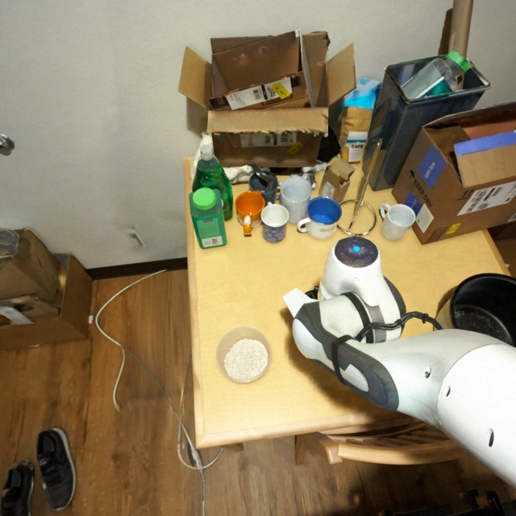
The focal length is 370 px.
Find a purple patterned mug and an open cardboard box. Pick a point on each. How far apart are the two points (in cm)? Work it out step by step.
Purple patterned mug: at (271, 218), depth ≈ 112.5 cm
Open cardboard box: at (258, 124), depth ≈ 89.6 cm
Gap across the image ≈ 20.6 cm
Depth gap = 112.5 − 89.6 = 22.9 cm
Straight-line distance = √(gap across the image² + depth gap²) = √(20.6² + 22.9²) = 30.8 cm
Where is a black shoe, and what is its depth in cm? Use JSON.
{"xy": [58, 485], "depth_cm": 142.8}
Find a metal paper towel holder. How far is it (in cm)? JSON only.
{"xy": [360, 201], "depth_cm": 110.0}
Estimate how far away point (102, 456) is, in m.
1.533
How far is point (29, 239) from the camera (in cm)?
153.2
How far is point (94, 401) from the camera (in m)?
1.639
